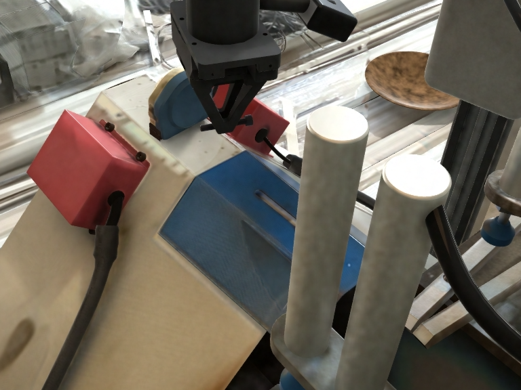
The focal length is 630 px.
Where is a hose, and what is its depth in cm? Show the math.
Location: (491, 321)
Edge pixels: (428, 214), (514, 358)
Apparent size = √((514 - 428)² + (358 - 214)²) = 168 px
Actual size ≈ 6.2 cm
Distance from the camera = focal length · actual size / apparent size = 630 · 6.2 / 168 = 23.2 cm
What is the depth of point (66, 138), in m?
0.619
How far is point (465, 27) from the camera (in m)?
0.905
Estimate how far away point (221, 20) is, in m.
0.464
